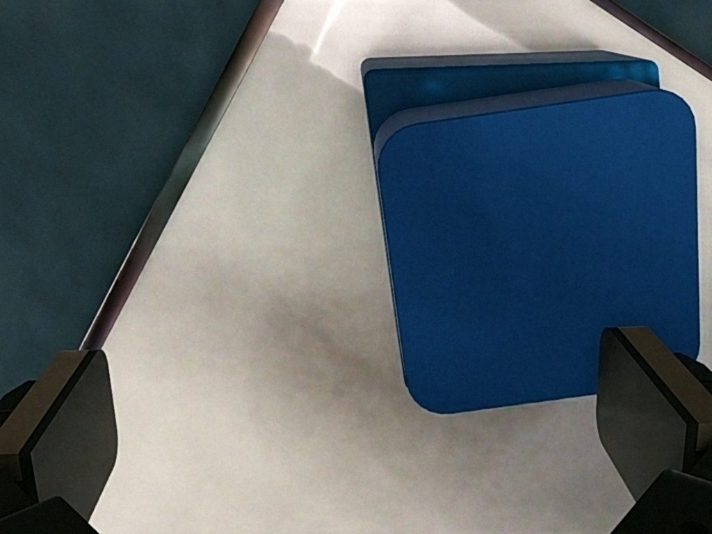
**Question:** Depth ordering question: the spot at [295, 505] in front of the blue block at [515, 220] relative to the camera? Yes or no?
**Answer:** no

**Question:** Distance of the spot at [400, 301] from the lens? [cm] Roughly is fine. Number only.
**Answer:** 17

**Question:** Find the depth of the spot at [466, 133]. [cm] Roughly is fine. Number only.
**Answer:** 16

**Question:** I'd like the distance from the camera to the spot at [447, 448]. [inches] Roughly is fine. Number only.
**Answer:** 10

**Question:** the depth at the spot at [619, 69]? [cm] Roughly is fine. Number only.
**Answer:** 18

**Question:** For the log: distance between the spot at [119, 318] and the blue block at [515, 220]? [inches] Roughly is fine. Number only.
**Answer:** 5

